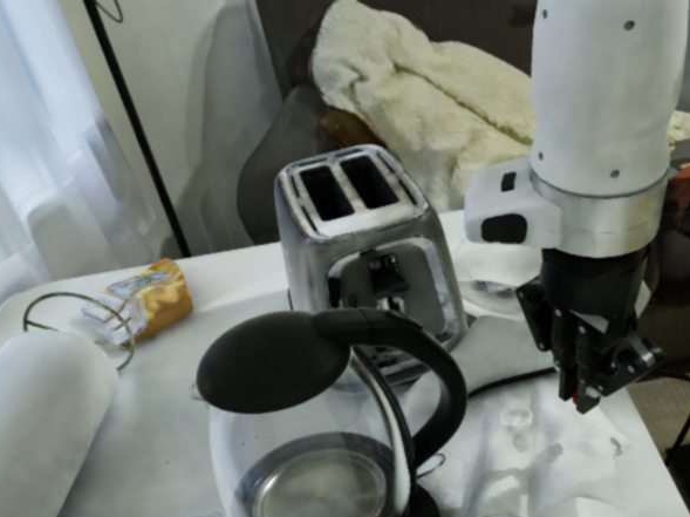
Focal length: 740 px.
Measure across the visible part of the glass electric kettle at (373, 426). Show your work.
Actual span ~ 21.1 cm
Endpoints: (214, 475), (467, 398)
Apparent span = sqrt((467 - 214)**2 + (475 - 398)**2) = 264 px
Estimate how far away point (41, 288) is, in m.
1.095
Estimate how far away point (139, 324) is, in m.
0.942
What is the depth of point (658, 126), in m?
0.425
